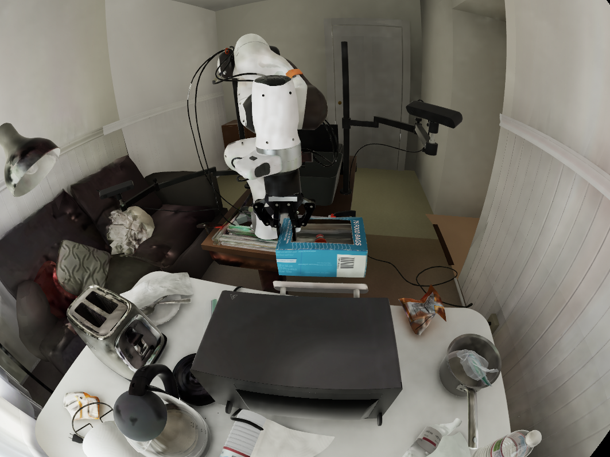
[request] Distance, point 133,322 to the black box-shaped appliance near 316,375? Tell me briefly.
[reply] Somewhere around 44.2 centimeters.
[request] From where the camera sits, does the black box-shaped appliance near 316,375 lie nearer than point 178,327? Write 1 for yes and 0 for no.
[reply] 1
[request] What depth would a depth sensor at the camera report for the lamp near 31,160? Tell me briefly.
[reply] Depth: 34.0 centimeters.
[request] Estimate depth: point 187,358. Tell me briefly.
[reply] Roughly 57.3 centimeters.
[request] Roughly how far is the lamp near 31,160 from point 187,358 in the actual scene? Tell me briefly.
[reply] Somewhere around 62.3 centimeters.
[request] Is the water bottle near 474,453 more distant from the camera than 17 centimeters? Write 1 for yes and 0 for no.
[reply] 1
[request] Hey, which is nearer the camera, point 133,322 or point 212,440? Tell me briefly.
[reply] Point 212,440 is closest.
